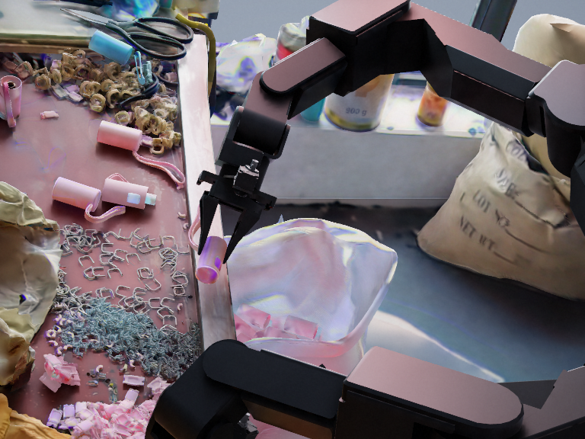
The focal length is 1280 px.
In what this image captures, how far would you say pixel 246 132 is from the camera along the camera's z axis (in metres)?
1.653

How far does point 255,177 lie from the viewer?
5.154 ft

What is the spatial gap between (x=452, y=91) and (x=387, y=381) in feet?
2.158

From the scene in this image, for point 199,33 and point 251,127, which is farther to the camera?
point 199,33

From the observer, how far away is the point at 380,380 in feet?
3.989

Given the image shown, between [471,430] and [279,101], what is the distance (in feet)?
2.119

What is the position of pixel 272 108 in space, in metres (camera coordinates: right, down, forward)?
(-0.026, -0.144, 1.671)

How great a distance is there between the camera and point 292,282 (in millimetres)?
2394

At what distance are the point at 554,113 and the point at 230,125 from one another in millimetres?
415

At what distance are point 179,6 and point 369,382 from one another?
0.999 m

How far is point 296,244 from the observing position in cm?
229.5

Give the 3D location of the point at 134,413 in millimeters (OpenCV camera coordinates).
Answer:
(-186, 228, 1509)

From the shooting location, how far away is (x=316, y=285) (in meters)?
2.379

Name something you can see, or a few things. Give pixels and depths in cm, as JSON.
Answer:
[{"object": "black scissors", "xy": [128, 36], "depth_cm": 195.6}, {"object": "pink hollow cylinder", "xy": [212, 264], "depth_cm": 162.7}]

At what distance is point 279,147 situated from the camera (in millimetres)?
1671

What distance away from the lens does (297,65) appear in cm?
172.1

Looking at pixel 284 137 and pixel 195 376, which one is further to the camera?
pixel 284 137

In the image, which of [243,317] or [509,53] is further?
[243,317]
